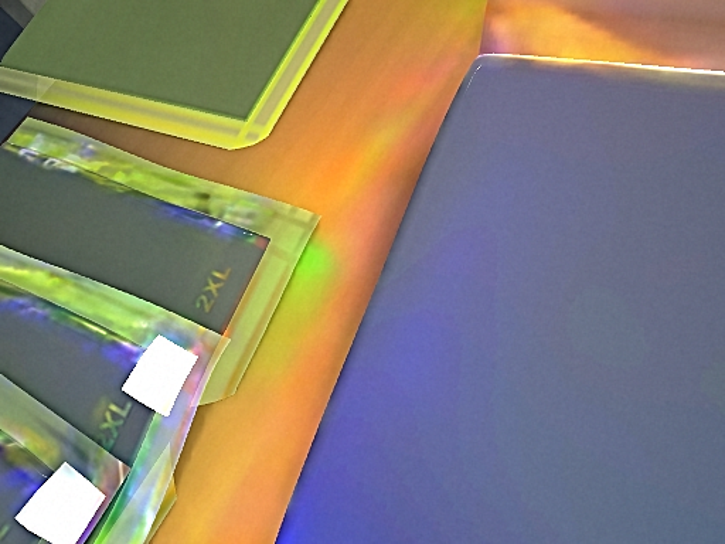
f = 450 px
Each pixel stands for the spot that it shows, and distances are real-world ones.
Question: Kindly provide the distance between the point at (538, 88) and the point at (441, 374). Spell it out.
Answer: Thirteen centimetres.

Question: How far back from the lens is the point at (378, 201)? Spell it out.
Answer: Thirty-three centimetres.

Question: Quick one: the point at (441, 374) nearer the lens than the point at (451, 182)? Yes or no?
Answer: Yes.

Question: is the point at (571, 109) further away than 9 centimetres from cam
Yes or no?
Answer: Yes.

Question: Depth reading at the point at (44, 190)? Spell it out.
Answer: Forty centimetres.

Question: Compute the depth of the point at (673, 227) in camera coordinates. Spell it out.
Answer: Sixteen centimetres.

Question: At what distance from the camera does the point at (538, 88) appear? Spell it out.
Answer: Nineteen centimetres.

